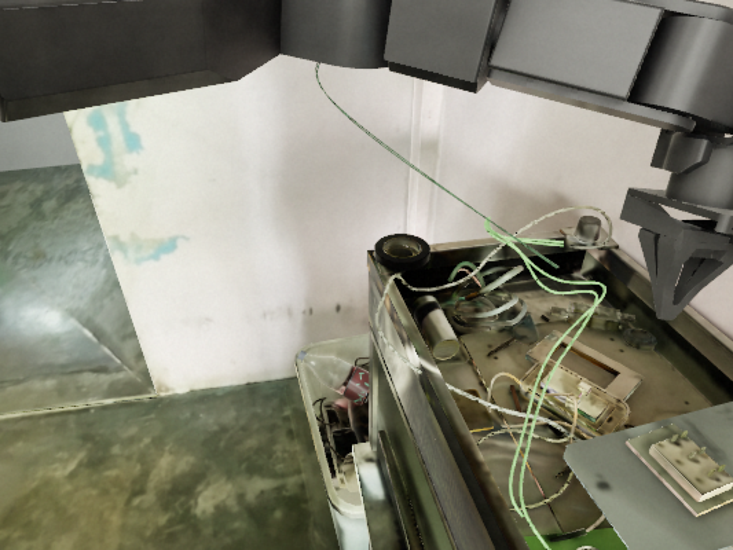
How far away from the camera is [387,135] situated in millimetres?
1398

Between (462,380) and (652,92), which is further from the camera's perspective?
(462,380)

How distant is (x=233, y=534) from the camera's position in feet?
4.54

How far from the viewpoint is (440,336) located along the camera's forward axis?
65.4 cm

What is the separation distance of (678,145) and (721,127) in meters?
0.03

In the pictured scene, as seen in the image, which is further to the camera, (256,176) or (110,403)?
(110,403)

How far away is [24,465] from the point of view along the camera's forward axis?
5.077 ft

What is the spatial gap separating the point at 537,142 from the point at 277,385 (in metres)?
1.24

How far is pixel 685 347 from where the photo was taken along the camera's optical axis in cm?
64.7

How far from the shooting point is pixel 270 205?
1450mm

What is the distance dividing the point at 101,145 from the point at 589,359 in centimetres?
119.5

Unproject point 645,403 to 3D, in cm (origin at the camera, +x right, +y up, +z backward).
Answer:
(31.3, -14.4, -60.2)

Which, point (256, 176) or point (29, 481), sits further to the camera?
point (29, 481)

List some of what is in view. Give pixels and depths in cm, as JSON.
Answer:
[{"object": "cream socket block", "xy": [717, 484], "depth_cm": 41.3}, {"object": "black tape roll", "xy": [399, 264], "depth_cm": 66.4}, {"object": "silver capacitor", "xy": [443, 334], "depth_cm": 65.5}, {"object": "grey coiled cable", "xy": [465, 307], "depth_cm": 72.9}]

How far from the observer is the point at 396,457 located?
76.8 cm

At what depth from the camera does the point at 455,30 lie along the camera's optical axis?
1.265 feet

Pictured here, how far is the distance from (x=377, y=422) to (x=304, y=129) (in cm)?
79.8

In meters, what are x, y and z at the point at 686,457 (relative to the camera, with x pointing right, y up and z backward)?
(0.257, -0.147, -0.433)
